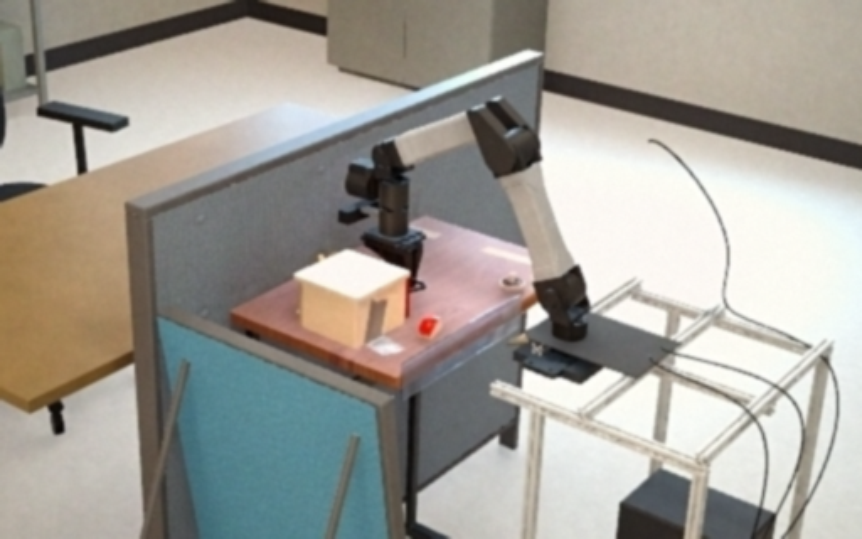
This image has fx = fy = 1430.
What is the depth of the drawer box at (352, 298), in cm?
261.5
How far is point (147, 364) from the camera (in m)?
2.511
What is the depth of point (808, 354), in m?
2.500
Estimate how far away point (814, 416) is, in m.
2.606
